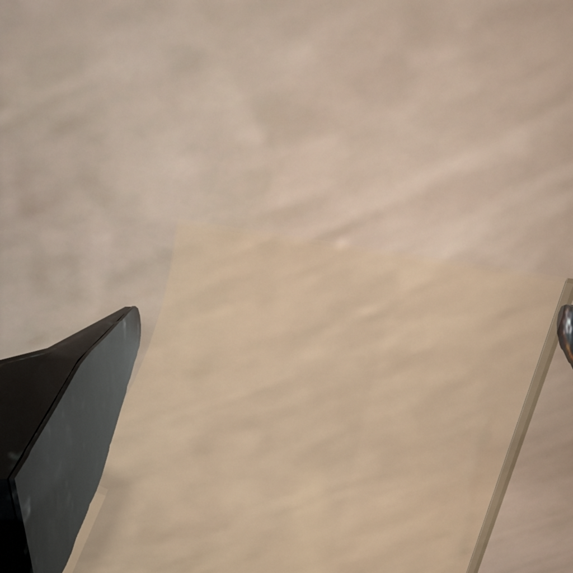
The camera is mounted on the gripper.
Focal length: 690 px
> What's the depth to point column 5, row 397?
8.7 cm
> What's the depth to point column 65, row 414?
8.8 cm
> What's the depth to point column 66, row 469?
8.8 cm
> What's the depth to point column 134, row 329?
12.6 cm
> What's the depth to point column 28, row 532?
7.5 cm
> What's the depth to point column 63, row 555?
8.7 cm
